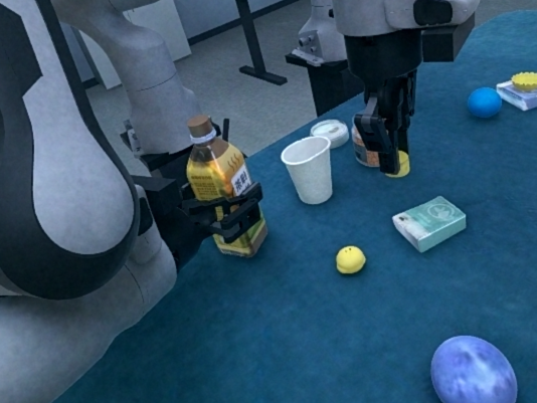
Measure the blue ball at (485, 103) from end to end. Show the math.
Physical span ≈ 4.9 cm
Edge pixels: (473, 91), (495, 113)
Span in the image = √((495 - 473)² + (113 - 91)²) = 31 px
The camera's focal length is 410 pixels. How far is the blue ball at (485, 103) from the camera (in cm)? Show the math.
Distance from the camera = focal length × physical span / span in the image = 410 × 4.9 / 31 = 64.8 cm
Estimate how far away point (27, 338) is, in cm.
28.8
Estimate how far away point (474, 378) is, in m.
0.313
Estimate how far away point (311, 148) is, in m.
0.635
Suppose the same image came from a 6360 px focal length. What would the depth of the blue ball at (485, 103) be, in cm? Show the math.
Distance from the camera = focal length × physical span / span in the image = 6360 × 4.9 / 31 = 1005.3 cm
